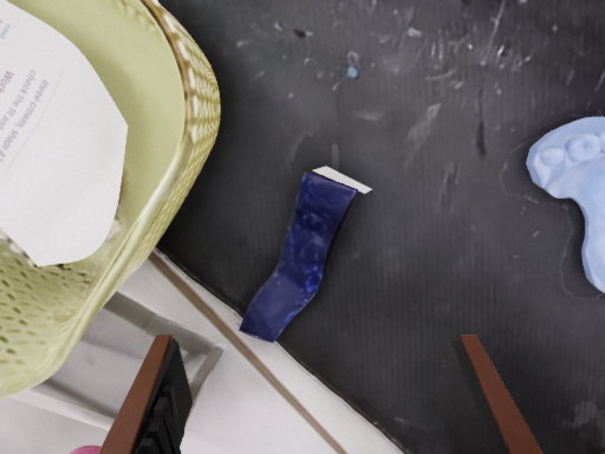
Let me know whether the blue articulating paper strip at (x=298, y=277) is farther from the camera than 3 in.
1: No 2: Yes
2

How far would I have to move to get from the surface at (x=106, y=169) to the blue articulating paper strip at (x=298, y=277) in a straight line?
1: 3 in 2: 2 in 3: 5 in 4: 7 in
1

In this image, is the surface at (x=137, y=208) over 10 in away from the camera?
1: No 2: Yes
1

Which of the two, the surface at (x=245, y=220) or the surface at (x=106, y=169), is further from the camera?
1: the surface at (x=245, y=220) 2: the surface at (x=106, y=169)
1

